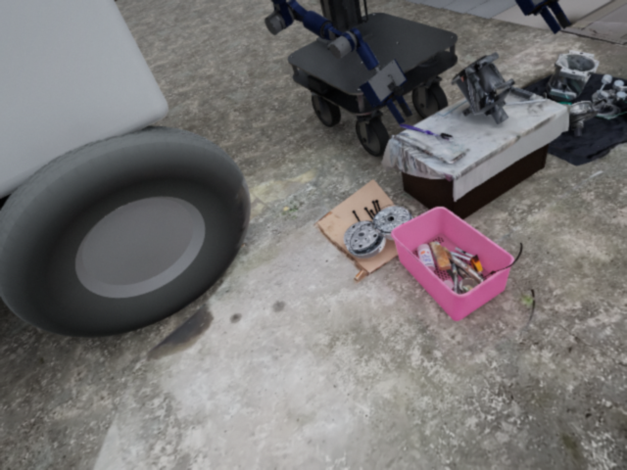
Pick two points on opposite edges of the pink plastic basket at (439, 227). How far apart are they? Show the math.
Actual size ≈ 33.3 cm
Edges: (417, 216), (492, 298)
Size in the image = sqrt((492 - 417)^2 + (298 - 216)^2) = 111 px
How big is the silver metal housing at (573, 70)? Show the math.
Actual size ≈ 19.9 cm
Edges: (563, 101), (580, 52)
Size in the image = sqrt((580 - 563)^2 + (101 - 52)^2) = 52 px
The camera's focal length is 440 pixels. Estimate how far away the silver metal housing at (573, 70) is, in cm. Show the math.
Distance = focal length * actual size / size in the image = 440 * 19.9 / 52 = 168.4 cm
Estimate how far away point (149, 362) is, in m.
1.411
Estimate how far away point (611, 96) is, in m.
1.751
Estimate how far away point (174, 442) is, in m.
1.211
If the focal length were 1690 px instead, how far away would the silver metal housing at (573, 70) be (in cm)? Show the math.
Distance = focal length * actual size / size in the image = 1690 * 19.9 / 52 = 646.8 cm
